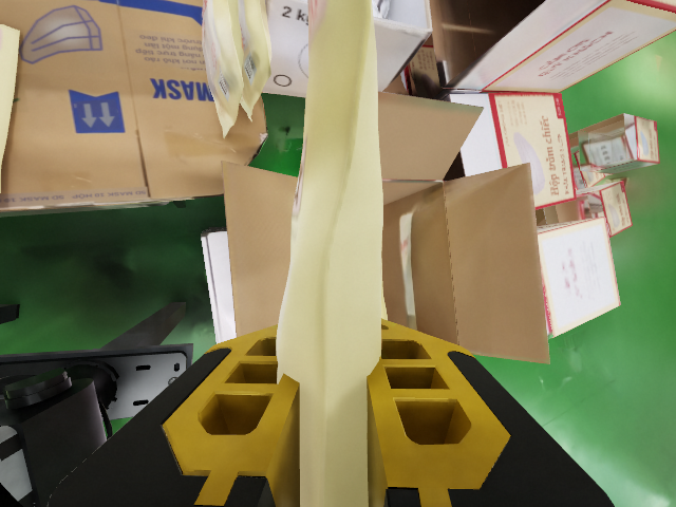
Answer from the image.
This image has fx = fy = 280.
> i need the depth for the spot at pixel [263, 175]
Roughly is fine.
approx. 0.23 m
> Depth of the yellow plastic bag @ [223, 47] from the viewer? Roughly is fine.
approx. 0.27 m
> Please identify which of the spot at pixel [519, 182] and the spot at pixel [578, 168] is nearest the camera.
the spot at pixel [519, 182]
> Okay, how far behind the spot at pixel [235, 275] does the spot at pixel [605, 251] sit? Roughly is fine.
approx. 0.31 m
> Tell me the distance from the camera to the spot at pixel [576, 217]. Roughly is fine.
approx. 1.38 m
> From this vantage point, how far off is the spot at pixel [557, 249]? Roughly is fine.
approx. 0.47 m
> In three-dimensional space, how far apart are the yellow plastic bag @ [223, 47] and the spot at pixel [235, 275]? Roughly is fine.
approx. 0.22 m
